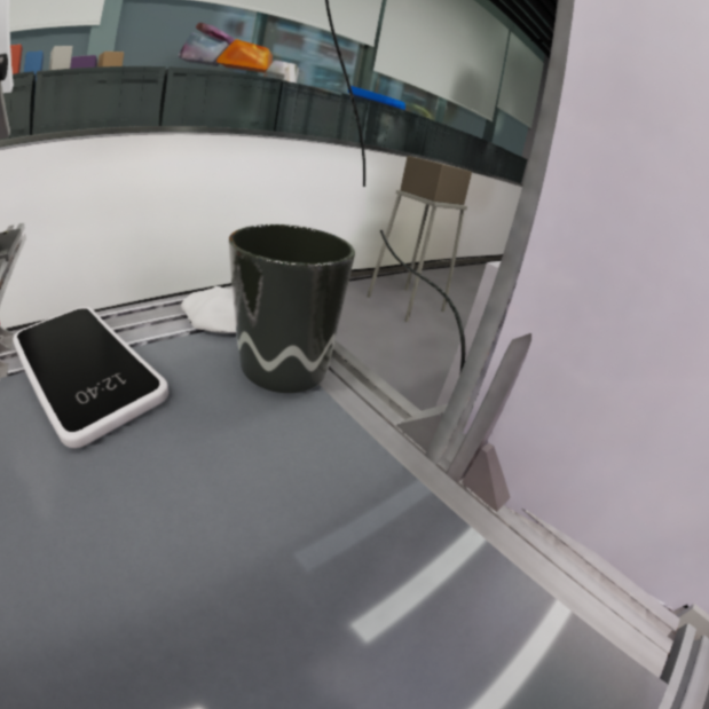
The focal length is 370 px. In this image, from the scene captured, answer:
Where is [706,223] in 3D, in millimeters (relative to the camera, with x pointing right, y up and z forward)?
(130, 44, 85)

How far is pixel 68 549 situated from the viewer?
0.390ft

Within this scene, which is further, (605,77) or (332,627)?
(332,627)

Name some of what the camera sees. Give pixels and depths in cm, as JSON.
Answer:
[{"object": "phone", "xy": [69, 362], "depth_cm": 20.7}, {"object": "tumbler", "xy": [270, 283], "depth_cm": 19.4}]

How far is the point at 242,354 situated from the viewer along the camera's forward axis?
24.3 centimetres

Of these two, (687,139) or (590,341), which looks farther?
(590,341)

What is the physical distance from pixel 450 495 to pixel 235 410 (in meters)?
0.144

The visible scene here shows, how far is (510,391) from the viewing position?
17.6cm

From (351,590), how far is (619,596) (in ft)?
0.555

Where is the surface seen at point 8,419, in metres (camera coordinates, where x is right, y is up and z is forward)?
(-0.223, -0.048, 0.161)

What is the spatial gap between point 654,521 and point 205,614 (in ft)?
0.737

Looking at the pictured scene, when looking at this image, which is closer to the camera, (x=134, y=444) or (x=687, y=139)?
(x=687, y=139)

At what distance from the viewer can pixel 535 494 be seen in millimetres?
191

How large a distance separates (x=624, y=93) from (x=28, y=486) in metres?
0.329

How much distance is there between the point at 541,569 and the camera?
164mm

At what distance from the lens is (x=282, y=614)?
0.419 feet

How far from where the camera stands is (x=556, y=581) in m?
0.157

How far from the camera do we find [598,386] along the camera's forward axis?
0.465ft
